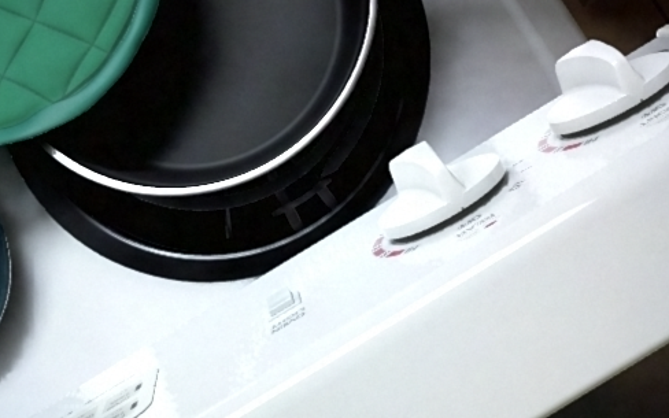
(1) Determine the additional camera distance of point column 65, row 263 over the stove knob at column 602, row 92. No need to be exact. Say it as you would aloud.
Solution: twenty-one centimetres
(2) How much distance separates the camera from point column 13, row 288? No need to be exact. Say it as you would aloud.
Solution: fifty-eight centimetres
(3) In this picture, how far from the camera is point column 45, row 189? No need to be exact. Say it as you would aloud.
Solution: fifty-eight centimetres
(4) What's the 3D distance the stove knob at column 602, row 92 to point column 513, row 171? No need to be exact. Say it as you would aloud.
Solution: four centimetres
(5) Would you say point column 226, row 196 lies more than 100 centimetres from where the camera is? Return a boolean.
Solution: false
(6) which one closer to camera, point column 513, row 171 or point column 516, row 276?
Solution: point column 516, row 276
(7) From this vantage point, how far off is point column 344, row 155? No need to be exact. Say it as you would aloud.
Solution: fifty-seven centimetres
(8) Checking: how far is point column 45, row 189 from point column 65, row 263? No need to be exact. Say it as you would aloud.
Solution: four centimetres
